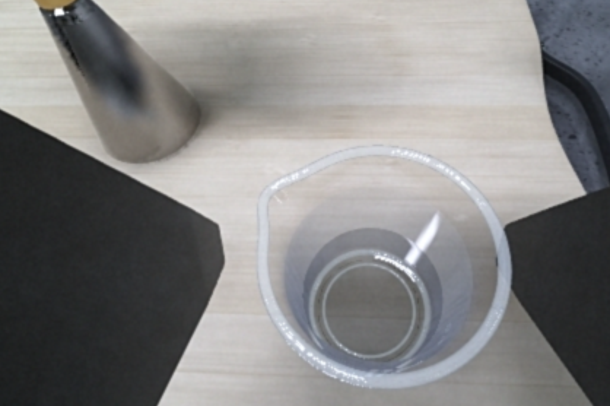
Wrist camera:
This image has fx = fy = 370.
Robot, is the silver metal jigger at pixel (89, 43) under 20 centimetres from your finger tips?
[A] Yes [B] No

A

what in-plane offset gets the end effector aligned with the clear glass beaker in the wrist cam view
Measure in centimetres.

Right: 0.5 centimetres and down: 1.5 centimetres

Test item: indicate whether the spot at pixel (26, 16) is located left or right of the gripper.
[A] left [B] right

A

